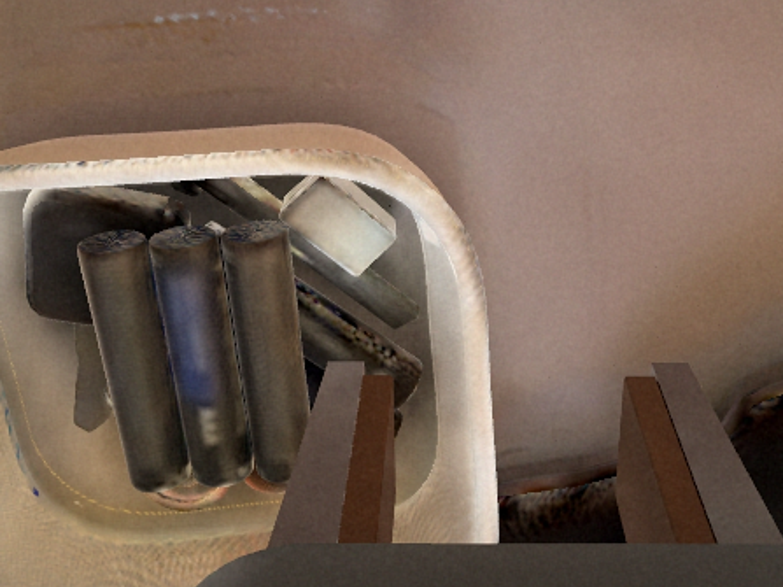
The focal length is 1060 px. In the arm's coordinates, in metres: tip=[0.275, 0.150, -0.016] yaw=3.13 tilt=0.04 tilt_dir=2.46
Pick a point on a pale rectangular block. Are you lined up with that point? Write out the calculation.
Pale rectangular block: at (342, 216)
Going straight down, the gripper lands at: (470, 187)
Offset right in the picture ~ -0.020 m
Offset up in the picture ~ 0.001 m
Picture right, in the arm's axes = (cos(yaw), sin(yaw)) = (cos(3.13), sin(3.13)) = (-1.000, 0.012)
Picture up, in the arm's axes = (-sin(yaw), cos(yaw)) = (-0.012, -1.000)
Move = offset right * picture right + offset up * picture up = -0.020 * (-1.000, 0.012) + 0.001 * (-0.012, -1.000) = (0.020, -0.001) m
New position = tip + move = (0.275, 0.150) + (0.020, -0.001) = (0.295, 0.149) m
Length of the move = sqrt(0.020**2 + (-0.001)**2) = 0.02002 m
Lined up (within 0.02 m)? 0.02002 >= 0.02, so no
